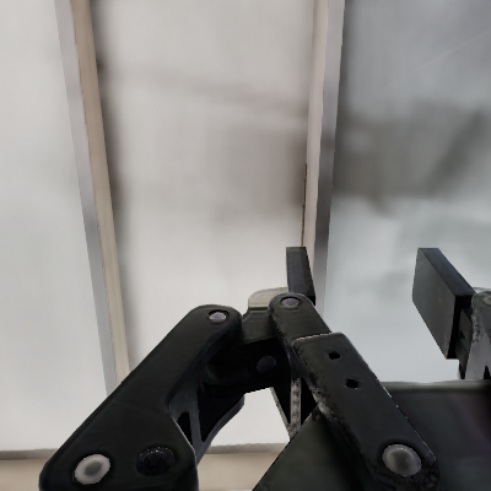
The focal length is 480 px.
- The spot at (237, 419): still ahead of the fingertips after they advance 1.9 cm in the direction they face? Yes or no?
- Yes
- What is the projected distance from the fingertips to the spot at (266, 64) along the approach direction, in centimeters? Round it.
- 5 cm
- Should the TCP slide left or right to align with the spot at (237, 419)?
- Left
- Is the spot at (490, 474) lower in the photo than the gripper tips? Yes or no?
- Yes
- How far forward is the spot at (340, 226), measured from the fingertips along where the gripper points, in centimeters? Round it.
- 5 cm
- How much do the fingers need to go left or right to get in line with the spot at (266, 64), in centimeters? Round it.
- 3 cm left
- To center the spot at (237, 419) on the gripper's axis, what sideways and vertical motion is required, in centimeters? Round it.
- 5 cm left / 11 cm down
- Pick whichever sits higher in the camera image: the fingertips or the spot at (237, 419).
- The fingertips
